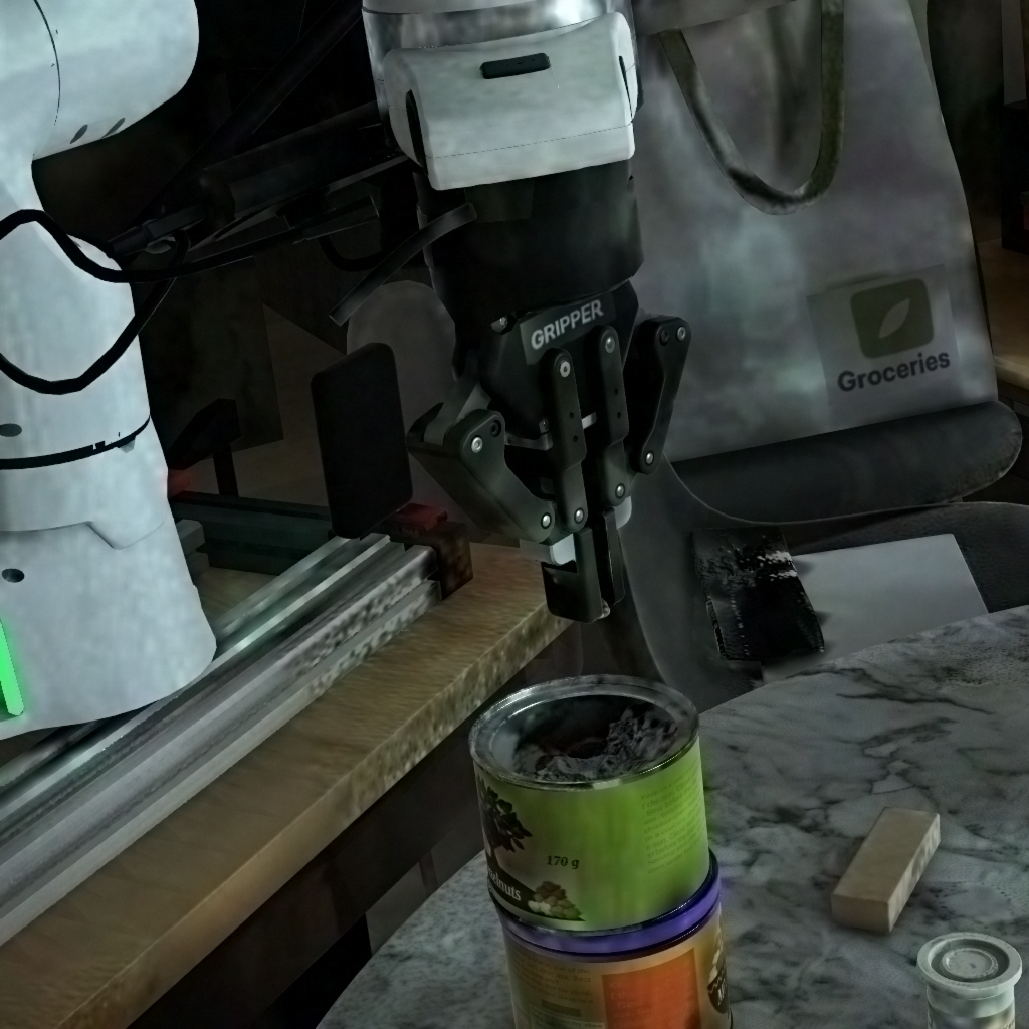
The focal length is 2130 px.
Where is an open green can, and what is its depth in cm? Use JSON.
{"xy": [583, 864], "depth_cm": 76.3}
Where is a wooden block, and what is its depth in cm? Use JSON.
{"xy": [893, 874], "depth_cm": 89.5}
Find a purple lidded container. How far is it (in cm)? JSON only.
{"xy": [583, 943], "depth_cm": 77.5}
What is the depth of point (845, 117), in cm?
210.5
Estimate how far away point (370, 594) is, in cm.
125.2
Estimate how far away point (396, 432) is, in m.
1.32
